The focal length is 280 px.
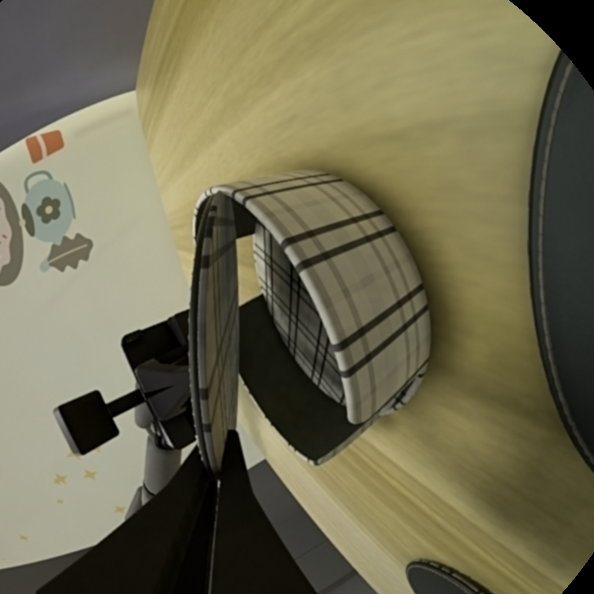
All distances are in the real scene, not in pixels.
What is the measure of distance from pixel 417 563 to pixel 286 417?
0.438 ft

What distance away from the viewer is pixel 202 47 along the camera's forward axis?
0.113 m

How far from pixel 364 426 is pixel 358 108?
11.3 cm

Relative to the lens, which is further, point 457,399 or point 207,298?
point 457,399

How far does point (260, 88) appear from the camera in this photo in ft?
0.317

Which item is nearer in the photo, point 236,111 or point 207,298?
point 207,298

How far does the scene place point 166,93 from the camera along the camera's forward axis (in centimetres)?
18.8

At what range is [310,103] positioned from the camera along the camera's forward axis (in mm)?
81

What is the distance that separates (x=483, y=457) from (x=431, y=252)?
6.8 centimetres

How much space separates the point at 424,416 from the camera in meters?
0.090

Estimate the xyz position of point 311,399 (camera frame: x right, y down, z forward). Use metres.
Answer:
(0.009, 0.055, 0.144)

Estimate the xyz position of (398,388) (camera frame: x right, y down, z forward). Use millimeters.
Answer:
(28, 24, 71)

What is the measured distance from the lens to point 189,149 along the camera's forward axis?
0.194 m

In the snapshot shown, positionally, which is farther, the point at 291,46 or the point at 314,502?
the point at 314,502

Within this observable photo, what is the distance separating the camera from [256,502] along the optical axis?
0.160 feet

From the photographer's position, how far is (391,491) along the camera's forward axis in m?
0.124

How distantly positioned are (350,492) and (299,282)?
0.161 meters
